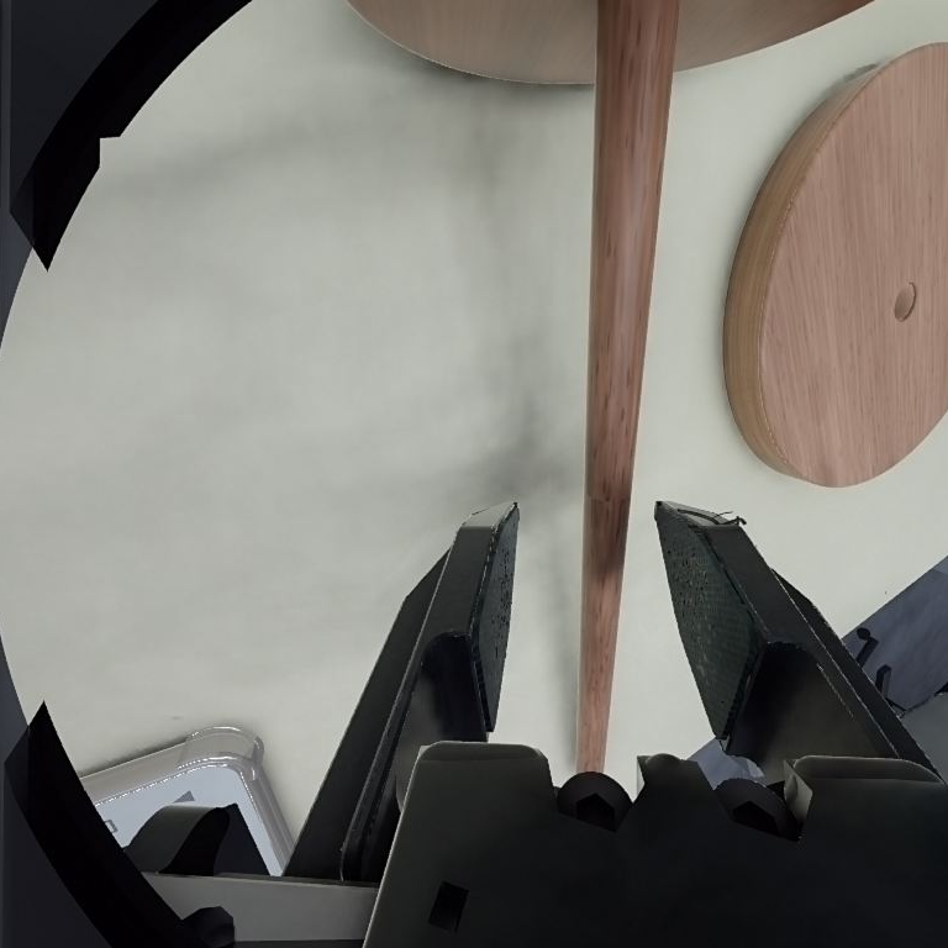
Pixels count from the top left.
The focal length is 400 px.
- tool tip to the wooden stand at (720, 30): 99 mm
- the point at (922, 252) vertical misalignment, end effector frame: 61 mm up
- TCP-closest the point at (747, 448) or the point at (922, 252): the point at (747, 448)
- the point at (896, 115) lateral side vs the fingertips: right
